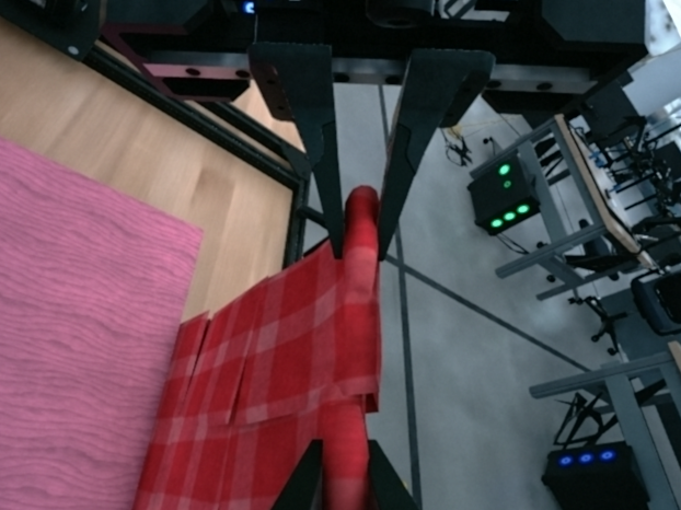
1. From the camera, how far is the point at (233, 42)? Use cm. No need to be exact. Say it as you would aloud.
Sixteen centimetres.
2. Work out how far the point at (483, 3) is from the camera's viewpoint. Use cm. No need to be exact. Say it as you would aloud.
Sixteen centimetres.
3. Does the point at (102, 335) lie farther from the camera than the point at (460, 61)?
Yes.
